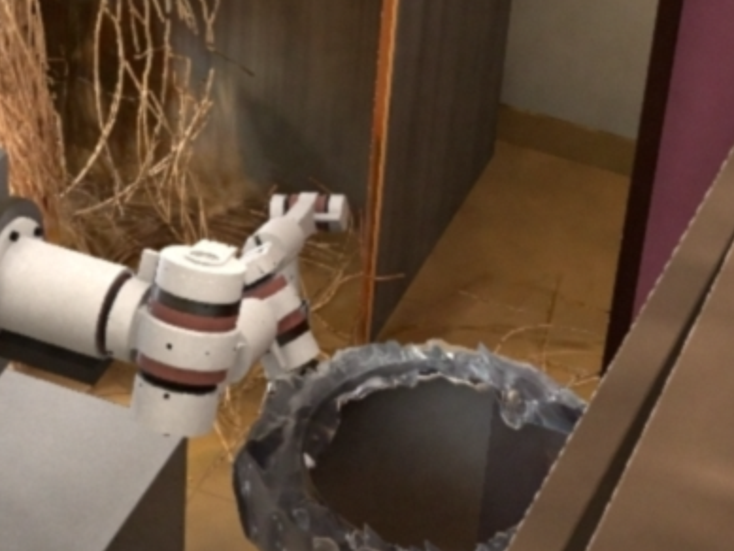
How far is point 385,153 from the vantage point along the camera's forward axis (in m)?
3.470

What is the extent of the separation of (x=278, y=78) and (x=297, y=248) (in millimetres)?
788

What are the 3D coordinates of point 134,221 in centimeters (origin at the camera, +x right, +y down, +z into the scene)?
(-34.7, -8.0, 386.4)

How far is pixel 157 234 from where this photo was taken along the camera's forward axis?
384.2 cm

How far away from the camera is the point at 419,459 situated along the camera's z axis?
3.217 m

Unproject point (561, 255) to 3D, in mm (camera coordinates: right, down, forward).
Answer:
(290, -30, 3868)

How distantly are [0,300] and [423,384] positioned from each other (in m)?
0.759

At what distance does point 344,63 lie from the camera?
372.3 cm

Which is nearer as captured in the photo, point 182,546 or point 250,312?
point 250,312

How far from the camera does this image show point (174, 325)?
97.27 inches

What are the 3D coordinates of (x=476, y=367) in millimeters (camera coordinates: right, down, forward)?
(131, 110, 3111)

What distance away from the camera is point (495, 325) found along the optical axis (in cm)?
372.6

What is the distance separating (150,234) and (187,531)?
0.633 meters

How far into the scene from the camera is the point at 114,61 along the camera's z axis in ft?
12.733

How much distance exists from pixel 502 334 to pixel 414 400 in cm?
57.8

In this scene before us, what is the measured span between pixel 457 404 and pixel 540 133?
0.986m

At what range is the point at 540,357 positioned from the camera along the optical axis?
3676 millimetres

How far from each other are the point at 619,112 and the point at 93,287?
165.0 centimetres

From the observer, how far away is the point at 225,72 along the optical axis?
3.814m
